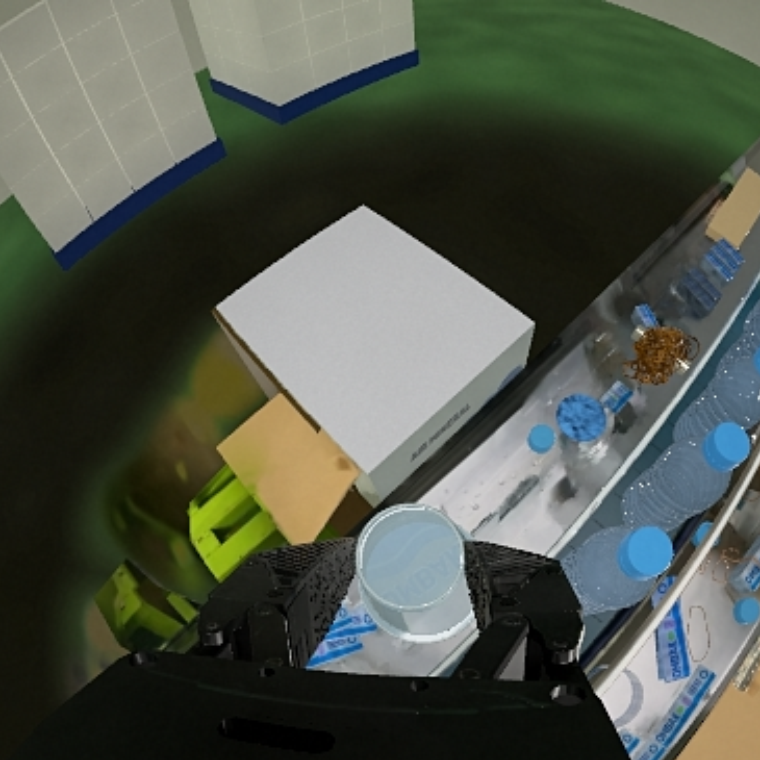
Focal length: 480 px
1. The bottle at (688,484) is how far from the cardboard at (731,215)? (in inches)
28.5 inches
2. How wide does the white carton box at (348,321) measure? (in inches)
14.7 inches
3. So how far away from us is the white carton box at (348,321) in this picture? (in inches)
21.4 inches
